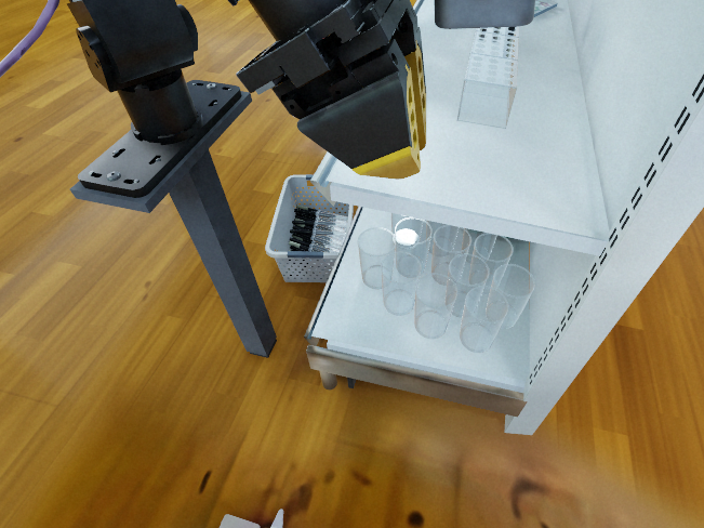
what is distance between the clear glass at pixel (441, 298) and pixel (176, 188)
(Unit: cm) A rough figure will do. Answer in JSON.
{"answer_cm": 42}
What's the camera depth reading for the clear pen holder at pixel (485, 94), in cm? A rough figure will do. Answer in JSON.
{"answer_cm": 46}
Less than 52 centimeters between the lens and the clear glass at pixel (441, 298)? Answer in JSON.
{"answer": false}
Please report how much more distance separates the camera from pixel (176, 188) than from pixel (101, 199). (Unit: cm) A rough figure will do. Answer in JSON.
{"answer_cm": 9}
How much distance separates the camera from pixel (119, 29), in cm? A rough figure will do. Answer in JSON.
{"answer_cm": 35}
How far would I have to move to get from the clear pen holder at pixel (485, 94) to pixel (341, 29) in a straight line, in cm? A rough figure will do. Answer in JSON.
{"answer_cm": 36}
